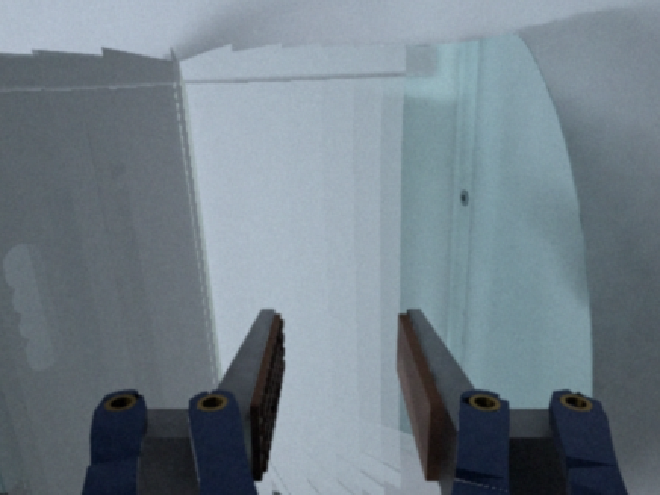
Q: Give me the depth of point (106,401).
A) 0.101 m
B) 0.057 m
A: A)
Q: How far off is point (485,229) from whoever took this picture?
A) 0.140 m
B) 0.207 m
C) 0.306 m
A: C)
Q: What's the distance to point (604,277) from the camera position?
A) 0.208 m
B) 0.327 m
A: B)
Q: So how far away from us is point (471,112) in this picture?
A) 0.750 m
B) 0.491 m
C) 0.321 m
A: C)
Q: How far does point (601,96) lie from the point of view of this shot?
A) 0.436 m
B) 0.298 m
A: B)
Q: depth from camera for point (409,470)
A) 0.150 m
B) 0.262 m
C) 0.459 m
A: C)
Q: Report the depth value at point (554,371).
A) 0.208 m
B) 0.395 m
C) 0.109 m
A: A)
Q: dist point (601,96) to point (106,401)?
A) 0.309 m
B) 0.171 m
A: A)
